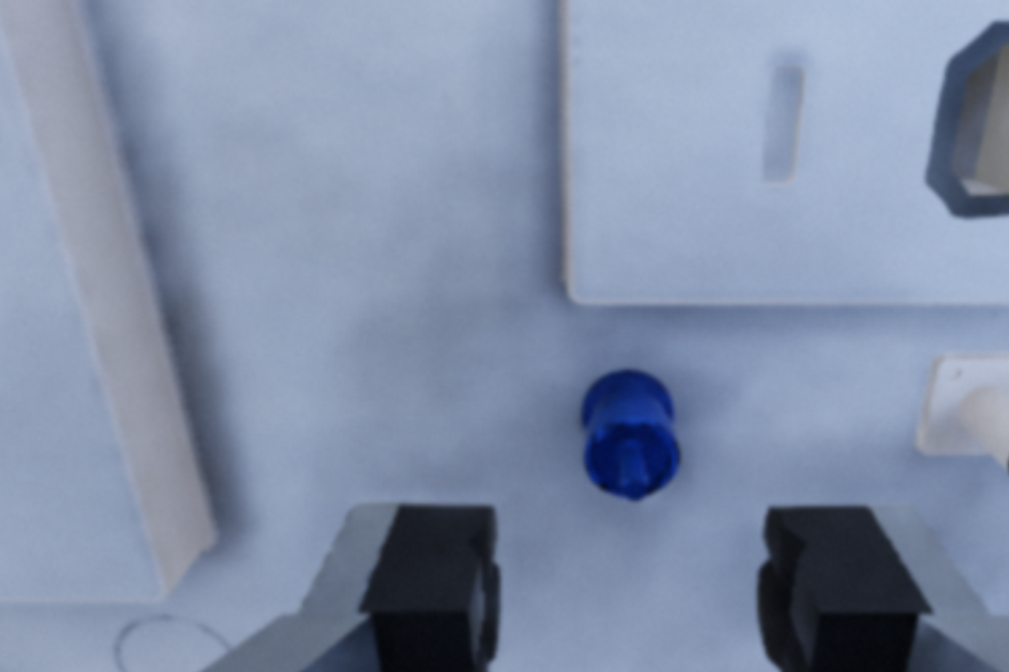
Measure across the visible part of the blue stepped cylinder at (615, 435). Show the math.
True span ≈ 1.3 cm
Endpoints: (583, 438), (673, 432)
Span in the image = √((673 − 583)² + (438 − 432)²) = 90 px
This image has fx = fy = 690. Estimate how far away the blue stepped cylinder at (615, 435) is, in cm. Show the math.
Depth = focal length × true span / span in the image = 690 × 1.3 / 90 = 10.0 cm
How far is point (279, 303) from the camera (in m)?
0.105
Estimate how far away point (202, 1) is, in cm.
8.9
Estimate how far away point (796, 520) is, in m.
0.069
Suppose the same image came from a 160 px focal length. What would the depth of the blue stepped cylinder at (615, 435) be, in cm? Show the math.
Depth = focal length × true span / span in the image = 160 × 1.3 / 90 = 2.3 cm
